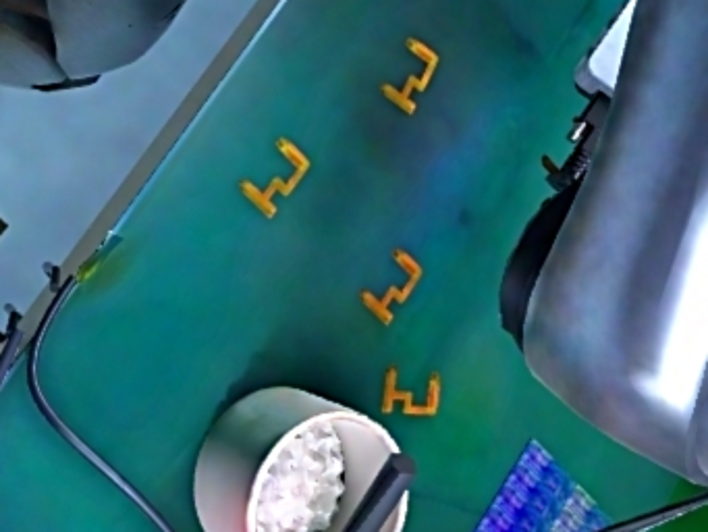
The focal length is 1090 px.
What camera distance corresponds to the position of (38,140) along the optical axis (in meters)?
1.199

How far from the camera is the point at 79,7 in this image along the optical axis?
0.680m

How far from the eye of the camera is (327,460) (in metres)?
0.554

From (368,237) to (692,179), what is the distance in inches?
12.19

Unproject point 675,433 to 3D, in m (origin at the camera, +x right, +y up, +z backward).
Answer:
(0.074, -0.038, -0.284)

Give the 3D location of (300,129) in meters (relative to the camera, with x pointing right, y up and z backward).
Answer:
(-0.028, 0.067, -0.532)

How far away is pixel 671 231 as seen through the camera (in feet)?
0.873

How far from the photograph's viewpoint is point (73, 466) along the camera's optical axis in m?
0.483

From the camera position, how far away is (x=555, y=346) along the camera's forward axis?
0.966 ft

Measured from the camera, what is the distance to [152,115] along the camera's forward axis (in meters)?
1.280

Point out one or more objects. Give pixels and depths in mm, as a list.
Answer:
- black power cords [40,397]: 451 mm

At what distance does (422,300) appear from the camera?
23.14 inches
